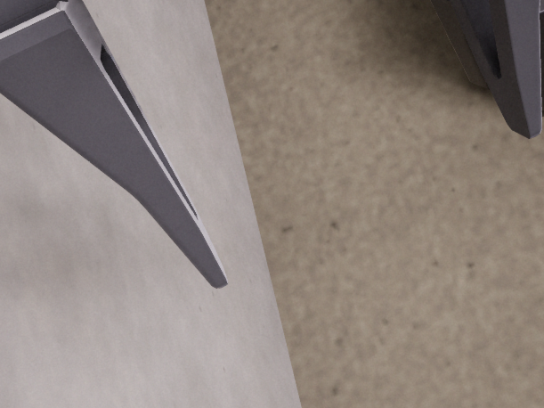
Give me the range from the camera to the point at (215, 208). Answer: 107.2 centimetres
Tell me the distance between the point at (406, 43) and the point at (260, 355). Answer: 39.7 centimetres
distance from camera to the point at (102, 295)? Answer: 76.3 centimetres
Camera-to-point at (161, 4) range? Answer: 113.5 centimetres
